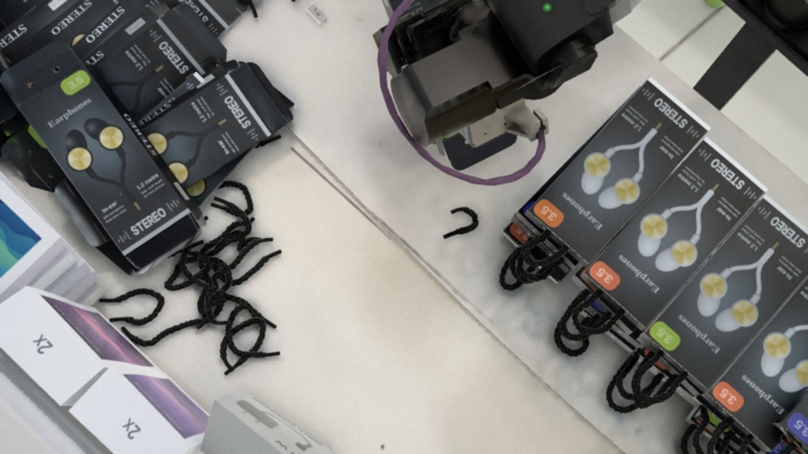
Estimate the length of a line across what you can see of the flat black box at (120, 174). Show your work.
True size ≈ 22.3 cm
Edge pixels: (33, 53), (176, 252)
Apparent size = sqrt((176 - 33)^2 + (252 - 53)^2) = 245 px
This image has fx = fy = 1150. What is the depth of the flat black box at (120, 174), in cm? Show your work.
Distance from the camera = focal length * true size / apparent size = 1150 * 22.3 / 245 = 104.7 cm
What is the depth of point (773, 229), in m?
1.001
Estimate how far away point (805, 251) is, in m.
0.996
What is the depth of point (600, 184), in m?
1.008
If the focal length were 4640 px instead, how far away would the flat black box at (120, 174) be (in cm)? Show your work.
Distance from the camera = focal length * true size / apparent size = 4640 * 22.3 / 245 = 422.3 cm
